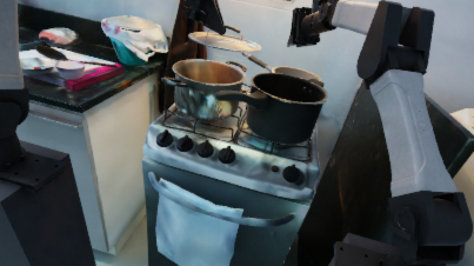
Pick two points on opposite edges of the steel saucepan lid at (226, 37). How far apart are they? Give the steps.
True size ≈ 16.2 cm
Opposite edges: (196, 31), (257, 43)
Size in pixels = √((257 - 196)² + (43 - 31)²) = 62 px
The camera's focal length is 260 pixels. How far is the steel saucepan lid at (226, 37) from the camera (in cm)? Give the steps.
Depth = focal length × true size / size in pixels = 260 × 16.2 / 62 = 67.9 cm
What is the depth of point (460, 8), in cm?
90.4
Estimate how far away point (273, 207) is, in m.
0.718
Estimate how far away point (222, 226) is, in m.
0.697
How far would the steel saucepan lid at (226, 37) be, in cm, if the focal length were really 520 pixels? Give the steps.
Depth = focal length × true size / size in pixels = 520 × 16.2 / 62 = 135.9 cm
